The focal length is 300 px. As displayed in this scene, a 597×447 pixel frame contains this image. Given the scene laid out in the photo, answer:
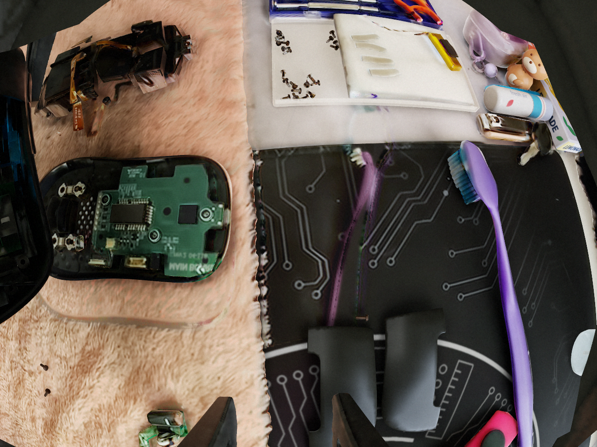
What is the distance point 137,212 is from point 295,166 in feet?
0.237

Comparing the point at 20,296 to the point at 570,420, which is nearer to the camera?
the point at 20,296

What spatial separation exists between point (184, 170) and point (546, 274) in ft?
0.654

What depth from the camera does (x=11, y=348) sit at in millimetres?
96

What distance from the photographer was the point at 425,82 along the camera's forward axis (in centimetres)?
14.2

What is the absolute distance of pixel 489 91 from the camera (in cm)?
14.8

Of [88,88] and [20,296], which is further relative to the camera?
[88,88]

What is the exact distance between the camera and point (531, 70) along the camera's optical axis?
0.140 meters

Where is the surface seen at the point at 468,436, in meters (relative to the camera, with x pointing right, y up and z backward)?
(0.086, -0.108, -0.107)

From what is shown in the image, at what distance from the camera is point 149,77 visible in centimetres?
12.8

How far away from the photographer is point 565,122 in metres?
0.145

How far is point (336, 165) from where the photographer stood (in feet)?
0.448

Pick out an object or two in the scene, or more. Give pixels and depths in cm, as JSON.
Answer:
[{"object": "purple toothbrush", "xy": [474, 168], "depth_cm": 12.1}, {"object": "yellow battery", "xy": [454, 65], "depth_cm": 14.5}, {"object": "nail clipper", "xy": [507, 127], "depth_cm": 14.4}, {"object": "black cover", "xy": [420, 360], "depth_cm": 11.0}]

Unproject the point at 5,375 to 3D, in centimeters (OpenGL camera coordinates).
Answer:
(-16.0, -8.3, -9.2)

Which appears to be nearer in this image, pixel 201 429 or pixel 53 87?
pixel 201 429

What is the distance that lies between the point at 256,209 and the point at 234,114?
49 millimetres

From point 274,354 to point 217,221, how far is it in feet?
0.192

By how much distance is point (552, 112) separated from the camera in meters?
0.146
